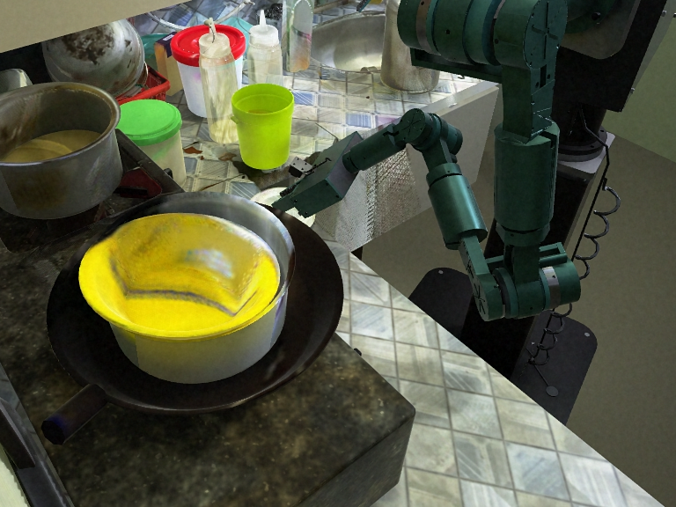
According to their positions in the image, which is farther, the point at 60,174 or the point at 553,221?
the point at 553,221

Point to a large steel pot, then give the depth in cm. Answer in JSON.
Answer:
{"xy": [29, 158], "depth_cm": 86.0}

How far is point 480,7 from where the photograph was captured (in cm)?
59.6

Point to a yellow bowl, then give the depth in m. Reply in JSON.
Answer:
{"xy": [188, 264], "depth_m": 0.677}

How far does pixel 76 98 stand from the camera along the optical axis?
873 millimetres

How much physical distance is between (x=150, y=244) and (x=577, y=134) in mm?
761

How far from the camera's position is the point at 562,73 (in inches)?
35.47

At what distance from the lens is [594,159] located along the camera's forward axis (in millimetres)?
1092

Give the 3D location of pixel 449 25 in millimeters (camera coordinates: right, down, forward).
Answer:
(111, -228, 618)

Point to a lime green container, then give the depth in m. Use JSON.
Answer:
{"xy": [271, 128], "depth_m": 1.162}

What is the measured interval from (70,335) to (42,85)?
1.467 feet

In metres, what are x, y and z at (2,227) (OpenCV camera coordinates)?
(-0.523, -0.040, 0.912)

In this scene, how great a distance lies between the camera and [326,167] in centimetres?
97.9

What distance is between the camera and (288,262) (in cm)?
63.0

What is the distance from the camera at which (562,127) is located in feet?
3.492

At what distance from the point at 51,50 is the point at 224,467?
90.7cm

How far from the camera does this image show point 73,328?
2.042 ft

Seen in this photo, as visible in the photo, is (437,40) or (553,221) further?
(553,221)

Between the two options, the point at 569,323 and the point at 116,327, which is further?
the point at 569,323

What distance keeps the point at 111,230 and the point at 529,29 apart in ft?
1.510
